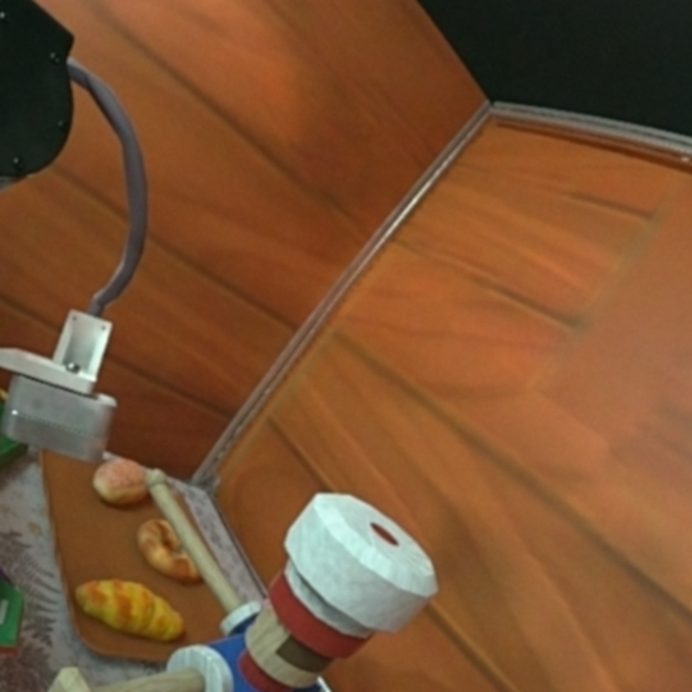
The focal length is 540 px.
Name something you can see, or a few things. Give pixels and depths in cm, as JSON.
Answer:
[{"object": "toy", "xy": [317, 595], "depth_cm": 21.9}, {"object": "yellow fake bread", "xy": [134, 615], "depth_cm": 48.0}, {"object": "oval bread", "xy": [118, 473], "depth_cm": 68.5}]

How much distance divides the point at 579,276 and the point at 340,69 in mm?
509

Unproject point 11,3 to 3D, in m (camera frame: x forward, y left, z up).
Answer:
(0.122, 0.106, 0.108)

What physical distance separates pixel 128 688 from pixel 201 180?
0.759 metres

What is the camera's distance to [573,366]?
2.160 ft

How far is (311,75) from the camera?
31.49 inches

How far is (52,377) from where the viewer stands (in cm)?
17.1

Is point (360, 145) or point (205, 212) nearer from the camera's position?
point (205, 212)

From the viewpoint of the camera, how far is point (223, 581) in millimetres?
338

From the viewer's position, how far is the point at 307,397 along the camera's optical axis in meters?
0.962

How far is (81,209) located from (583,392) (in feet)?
2.445

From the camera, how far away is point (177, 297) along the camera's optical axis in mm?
855

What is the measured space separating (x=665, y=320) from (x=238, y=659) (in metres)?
0.615

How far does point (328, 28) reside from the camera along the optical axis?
775 millimetres

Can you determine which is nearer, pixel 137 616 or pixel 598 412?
pixel 137 616

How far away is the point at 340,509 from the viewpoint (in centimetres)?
24.0

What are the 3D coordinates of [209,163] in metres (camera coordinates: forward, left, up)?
(0.788, 0.213, 0.283)
